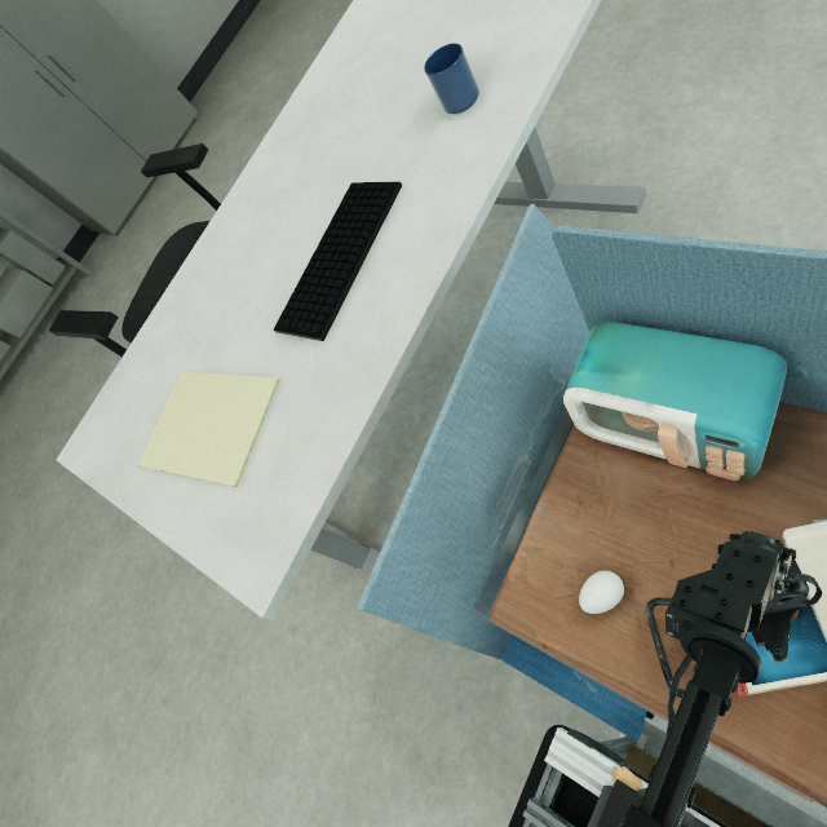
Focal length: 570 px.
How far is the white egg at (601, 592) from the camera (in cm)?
68.9
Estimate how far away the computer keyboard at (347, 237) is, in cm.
115.6
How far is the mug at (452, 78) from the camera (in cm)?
103.4
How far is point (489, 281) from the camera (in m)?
1.881
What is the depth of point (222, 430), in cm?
105.9
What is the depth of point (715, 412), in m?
0.594
